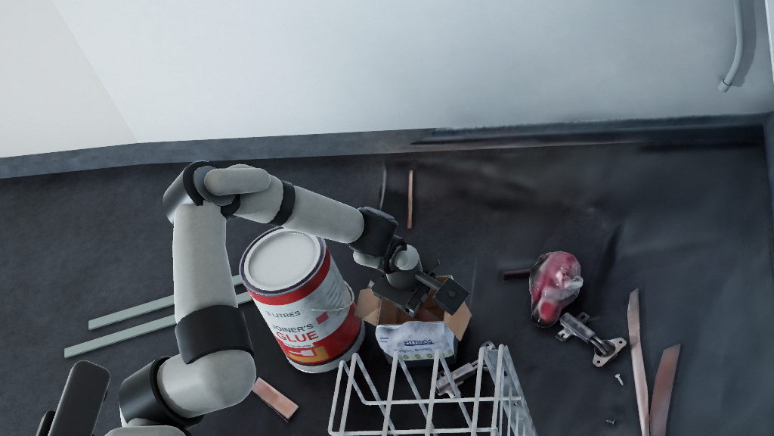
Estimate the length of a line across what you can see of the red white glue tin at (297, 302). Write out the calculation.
Real span ≈ 14.0 cm
Endpoints: (266, 321), (341, 276)
Span in pixels = √((341 − 266)² + (321 − 276)²) = 87 px
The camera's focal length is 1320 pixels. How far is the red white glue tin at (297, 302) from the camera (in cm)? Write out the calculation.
Distance from the camera = focal length × real span ÷ span in pixels = 1320 × 14.0 ÷ 87 = 212.4 cm
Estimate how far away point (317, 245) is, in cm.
208.1
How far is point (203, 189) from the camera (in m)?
1.729
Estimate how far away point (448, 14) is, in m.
2.224
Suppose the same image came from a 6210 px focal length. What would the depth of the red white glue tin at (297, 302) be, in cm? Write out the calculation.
Distance from the camera = focal length × real span ÷ span in pixels = 6210 × 14.0 ÷ 87 = 999.3 cm
